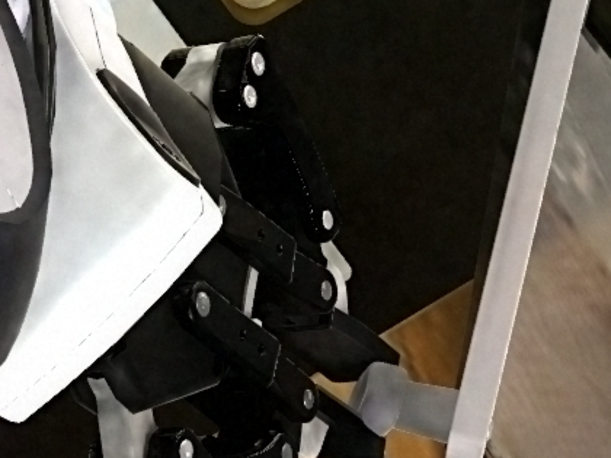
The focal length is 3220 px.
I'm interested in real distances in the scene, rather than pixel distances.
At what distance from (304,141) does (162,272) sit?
17.0 cm

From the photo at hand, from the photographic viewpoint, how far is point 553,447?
151.0 cm

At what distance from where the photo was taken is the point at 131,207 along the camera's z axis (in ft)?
2.157

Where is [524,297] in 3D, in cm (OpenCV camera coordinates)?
(9.7, 3.0, 142.0)

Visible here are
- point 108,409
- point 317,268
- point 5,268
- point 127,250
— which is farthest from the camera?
point 317,268

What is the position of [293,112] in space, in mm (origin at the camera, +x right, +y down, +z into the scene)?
(-3, -30, 823)

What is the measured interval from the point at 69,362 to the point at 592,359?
0.731 metres

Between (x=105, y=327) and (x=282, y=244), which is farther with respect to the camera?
(x=282, y=244)

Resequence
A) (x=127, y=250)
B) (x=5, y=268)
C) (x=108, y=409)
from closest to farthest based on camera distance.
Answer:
1. (x=5, y=268)
2. (x=127, y=250)
3. (x=108, y=409)

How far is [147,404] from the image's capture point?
76.6 cm

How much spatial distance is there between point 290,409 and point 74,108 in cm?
16.7

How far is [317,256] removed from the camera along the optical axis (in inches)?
33.05

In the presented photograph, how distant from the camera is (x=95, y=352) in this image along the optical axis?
2.187 feet

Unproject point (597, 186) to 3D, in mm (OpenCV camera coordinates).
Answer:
(113, -16, 1244)

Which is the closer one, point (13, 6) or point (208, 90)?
point (13, 6)

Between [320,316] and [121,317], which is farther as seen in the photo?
[320,316]

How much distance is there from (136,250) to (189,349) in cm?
12.6

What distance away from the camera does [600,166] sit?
1.228 m

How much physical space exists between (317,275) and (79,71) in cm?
17.2

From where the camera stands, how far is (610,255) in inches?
50.19

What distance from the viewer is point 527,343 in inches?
57.35

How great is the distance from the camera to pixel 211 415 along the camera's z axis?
32.45 inches

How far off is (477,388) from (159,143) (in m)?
0.152
